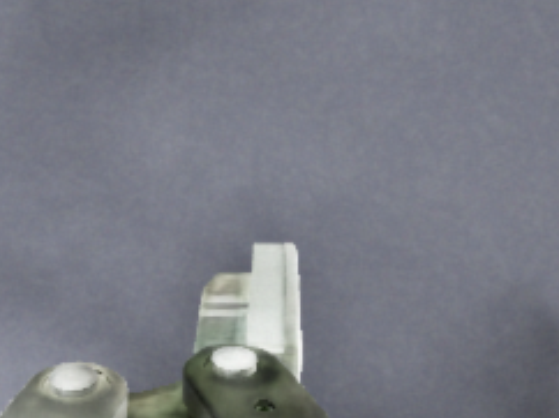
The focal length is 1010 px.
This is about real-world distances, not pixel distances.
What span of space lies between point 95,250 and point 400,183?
0.201 ft

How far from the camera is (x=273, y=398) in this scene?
0.114 meters

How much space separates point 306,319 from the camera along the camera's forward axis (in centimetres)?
20.3

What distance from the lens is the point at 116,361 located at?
0.215 meters

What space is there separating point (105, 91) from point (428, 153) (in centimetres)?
6.1

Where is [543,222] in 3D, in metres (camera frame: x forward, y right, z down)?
(0.194, 0.050, 0.003)

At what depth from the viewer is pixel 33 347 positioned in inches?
8.38

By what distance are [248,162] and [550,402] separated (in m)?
0.076

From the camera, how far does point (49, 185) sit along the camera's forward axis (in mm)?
189

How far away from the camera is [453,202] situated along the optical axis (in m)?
0.194

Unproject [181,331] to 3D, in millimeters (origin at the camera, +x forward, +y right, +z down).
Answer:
(209, -20, 25)

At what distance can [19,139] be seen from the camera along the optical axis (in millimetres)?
181

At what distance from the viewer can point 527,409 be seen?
0.205 m

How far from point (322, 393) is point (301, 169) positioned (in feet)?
0.156

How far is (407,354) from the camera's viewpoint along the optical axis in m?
0.203

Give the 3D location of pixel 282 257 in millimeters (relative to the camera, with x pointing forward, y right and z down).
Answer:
(153, 0, 7)
